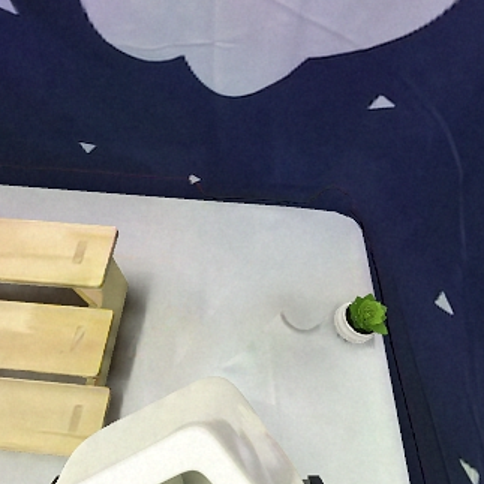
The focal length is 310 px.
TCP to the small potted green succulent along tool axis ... 0.267 meters.
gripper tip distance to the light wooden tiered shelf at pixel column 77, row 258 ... 0.231 meters.
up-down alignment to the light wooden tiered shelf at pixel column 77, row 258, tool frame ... Up by 0.072 meters.
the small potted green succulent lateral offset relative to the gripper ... Right by 0.198 meters.
